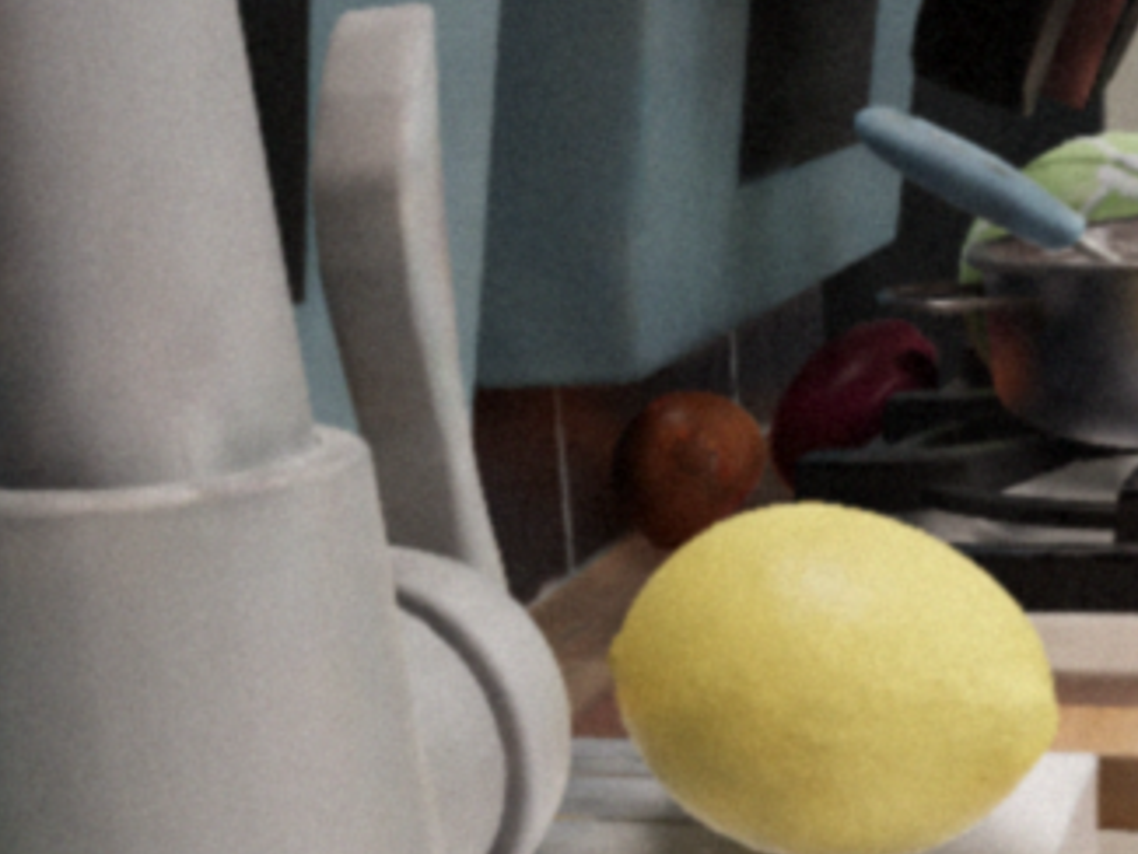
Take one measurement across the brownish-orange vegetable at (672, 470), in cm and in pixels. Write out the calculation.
Actual size: about 3.4 cm
Edge pixels: (619, 503), (755, 421)
Apparent size = sqrt((755 - 619)^2 + (503 - 421)^2) = 159 px
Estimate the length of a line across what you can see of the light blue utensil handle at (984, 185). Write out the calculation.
Actual size: about 4.9 cm
Edge pixels: (854, 120), (1092, 239)
Apparent size = sqrt((1092 - 854)^2 + (239 - 120)^2) = 266 px
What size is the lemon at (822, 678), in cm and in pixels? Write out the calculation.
Actual size: about 5.0 cm
Edge pixels: (686, 542), (972, 828)
Apparent size = sqrt((972 - 686)^2 + (828 - 542)^2) = 404 px
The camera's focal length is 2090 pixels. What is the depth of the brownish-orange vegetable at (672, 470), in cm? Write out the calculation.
Distance = focal length * actual size / apparent size = 2090 * 3.4 / 159 = 44.7 cm
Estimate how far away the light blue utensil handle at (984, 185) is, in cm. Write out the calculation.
Distance = focal length * actual size / apparent size = 2090 * 4.9 / 266 = 38.5 cm
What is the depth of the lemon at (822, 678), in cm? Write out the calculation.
Distance = focal length * actual size / apparent size = 2090 * 5.0 / 404 = 25.9 cm
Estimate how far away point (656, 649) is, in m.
0.258
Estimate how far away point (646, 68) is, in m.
0.344
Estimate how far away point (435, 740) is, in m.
0.174
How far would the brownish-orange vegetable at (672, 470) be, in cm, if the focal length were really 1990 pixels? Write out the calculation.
Distance = focal length * actual size / apparent size = 1990 * 3.4 / 159 = 42.6 cm
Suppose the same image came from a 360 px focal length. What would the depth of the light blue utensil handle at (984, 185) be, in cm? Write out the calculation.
Distance = focal length * actual size / apparent size = 360 * 4.9 / 266 = 6.6 cm
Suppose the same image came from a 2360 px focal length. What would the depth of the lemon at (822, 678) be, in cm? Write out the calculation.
Distance = focal length * actual size / apparent size = 2360 * 5.0 / 404 = 29.2 cm
